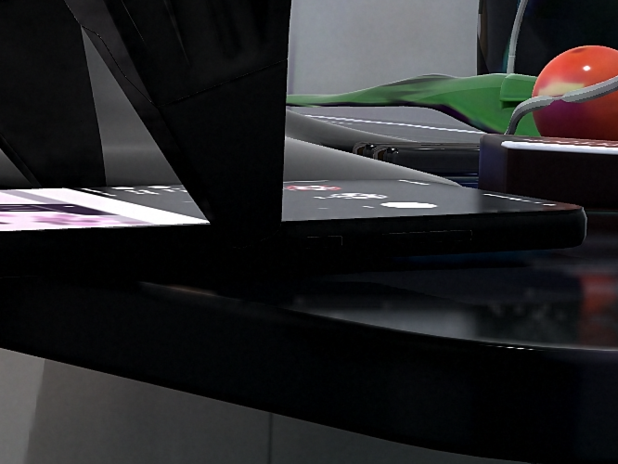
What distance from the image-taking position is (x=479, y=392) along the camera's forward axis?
316 mm

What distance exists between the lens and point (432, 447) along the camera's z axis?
321 millimetres

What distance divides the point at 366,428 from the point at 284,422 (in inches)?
35.58

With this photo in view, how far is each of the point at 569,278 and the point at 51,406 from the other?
3.367ft

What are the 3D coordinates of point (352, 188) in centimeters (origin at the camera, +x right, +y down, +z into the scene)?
(1.0, -1.0, 46.6)

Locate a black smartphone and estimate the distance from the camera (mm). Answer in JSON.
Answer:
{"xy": [400, 225], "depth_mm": 411}

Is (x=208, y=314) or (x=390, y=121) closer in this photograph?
(x=208, y=314)

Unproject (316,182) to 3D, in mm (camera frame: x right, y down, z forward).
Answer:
(2, -12, 480)

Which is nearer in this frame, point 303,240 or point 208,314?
point 208,314

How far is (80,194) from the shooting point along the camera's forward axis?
438 mm

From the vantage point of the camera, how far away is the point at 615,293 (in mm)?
385

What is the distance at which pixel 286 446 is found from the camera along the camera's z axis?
1229mm

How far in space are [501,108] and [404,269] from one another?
51.4 centimetres

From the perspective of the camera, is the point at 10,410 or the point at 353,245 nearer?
the point at 353,245

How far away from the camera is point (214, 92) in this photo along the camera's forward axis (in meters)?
0.37

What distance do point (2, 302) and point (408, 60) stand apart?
75.7 centimetres

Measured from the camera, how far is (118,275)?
1.258 feet

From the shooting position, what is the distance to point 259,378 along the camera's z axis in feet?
1.14

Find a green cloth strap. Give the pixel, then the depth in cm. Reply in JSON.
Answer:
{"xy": [488, 108], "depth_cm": 92.1}
